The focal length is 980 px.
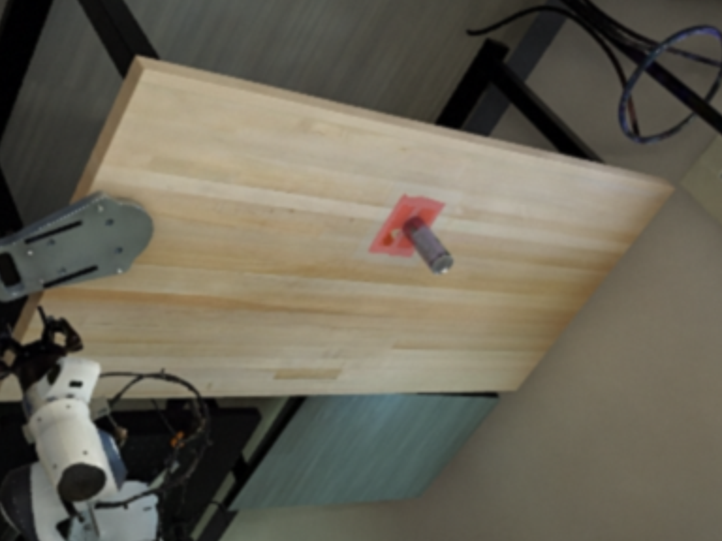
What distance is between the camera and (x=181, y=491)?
2.350 m

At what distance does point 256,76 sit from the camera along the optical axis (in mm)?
2592

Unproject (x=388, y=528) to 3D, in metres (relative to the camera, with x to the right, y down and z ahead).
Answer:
(0.090, 0.846, 3.221)

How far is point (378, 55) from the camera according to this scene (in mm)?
2737

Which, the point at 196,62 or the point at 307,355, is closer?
the point at 307,355

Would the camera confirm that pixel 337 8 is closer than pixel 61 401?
No

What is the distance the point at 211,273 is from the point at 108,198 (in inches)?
12.74

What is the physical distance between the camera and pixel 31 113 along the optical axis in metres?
2.364

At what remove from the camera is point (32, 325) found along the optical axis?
5.915 ft

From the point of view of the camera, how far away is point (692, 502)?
7.910 feet

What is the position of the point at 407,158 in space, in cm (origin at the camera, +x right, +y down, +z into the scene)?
(9.2, -22.3, 196.1)

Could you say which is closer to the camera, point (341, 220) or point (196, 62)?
point (341, 220)

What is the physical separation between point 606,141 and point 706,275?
1.604 feet

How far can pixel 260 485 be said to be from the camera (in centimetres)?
256.8

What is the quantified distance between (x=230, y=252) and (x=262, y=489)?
90.8 centimetres

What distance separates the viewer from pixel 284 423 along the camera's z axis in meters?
2.443

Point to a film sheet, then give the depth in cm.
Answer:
(431, 198), 207.9 cm

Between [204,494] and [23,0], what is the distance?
1.204m
